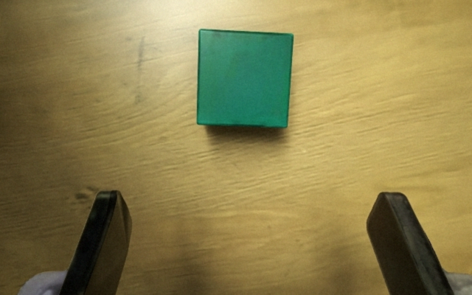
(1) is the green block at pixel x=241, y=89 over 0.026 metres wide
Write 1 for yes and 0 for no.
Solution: 1
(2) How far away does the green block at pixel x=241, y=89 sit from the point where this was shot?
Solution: That's 176 millimetres.
